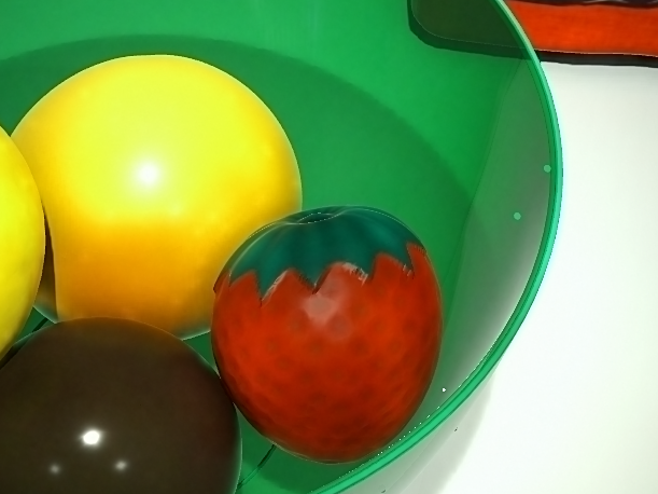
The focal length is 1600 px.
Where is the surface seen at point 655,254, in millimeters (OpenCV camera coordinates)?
(73, 2, 358)

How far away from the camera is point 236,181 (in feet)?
0.98

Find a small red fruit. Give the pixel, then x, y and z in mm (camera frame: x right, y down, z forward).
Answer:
(316, 386), at (-2, 24, 276)

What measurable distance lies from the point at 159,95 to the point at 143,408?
0.205 feet

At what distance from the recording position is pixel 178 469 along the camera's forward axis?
0.27m

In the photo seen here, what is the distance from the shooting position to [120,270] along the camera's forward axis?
29.6cm

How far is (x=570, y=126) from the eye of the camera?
38.0cm

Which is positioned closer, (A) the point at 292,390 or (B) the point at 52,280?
(A) the point at 292,390

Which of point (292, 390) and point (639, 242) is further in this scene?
point (639, 242)

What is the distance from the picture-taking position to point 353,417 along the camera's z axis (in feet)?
0.92

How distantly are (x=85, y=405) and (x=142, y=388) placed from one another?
10 millimetres

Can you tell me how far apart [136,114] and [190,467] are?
0.221ft

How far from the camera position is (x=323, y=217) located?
289 millimetres

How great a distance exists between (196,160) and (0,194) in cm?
4.1

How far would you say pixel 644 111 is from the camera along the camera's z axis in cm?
38.3

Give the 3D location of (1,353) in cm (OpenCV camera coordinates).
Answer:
(-5.7, 1.8, 27.7)

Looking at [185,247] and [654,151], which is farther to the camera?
[654,151]

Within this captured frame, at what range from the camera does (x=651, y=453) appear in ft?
1.07
